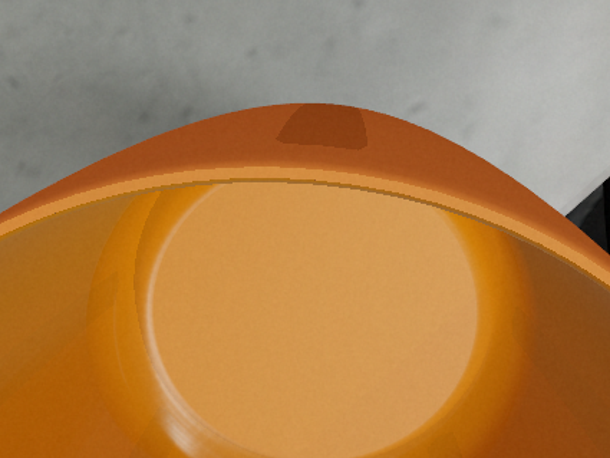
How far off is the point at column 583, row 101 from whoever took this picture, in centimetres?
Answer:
20.0 cm.
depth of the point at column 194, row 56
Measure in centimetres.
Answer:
20.0 cm.
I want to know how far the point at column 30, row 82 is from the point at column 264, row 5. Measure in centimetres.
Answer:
4.1 cm.
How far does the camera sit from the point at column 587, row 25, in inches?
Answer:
7.7 in.
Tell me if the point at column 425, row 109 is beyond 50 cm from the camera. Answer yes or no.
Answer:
No.
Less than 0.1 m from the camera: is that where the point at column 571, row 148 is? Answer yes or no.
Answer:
No.
